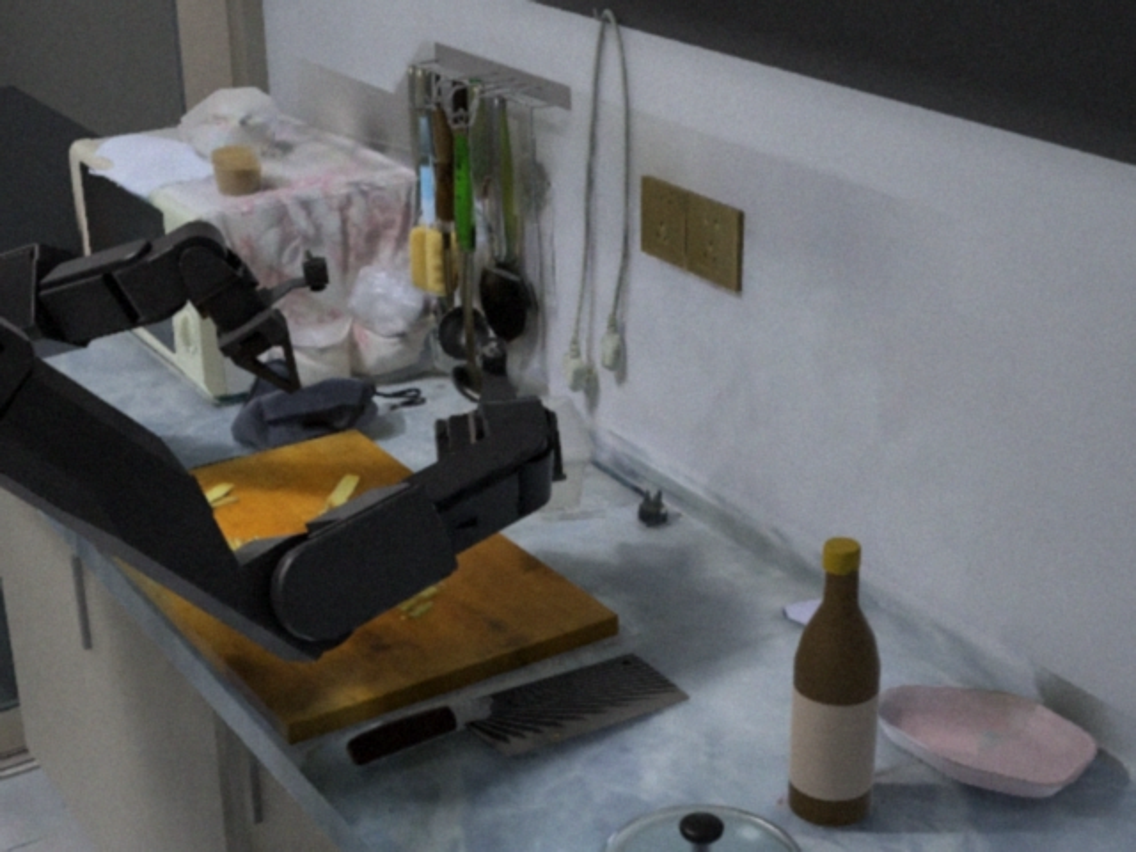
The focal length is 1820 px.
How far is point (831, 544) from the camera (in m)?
1.435
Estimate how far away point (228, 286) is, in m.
1.871
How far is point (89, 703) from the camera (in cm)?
235.5
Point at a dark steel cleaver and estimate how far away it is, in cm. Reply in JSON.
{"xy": [625, 696], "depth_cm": 168.2}
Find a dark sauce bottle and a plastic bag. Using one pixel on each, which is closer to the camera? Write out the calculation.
Dark sauce bottle: pixel (824, 733), depth ≈ 146.2 cm
Plastic bag: pixel (387, 302), depth ≈ 233.4 cm
Comparison: 146.2 < 233.4
Closer: dark sauce bottle
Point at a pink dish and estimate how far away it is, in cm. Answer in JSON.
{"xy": [968, 730], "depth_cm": 162.8}
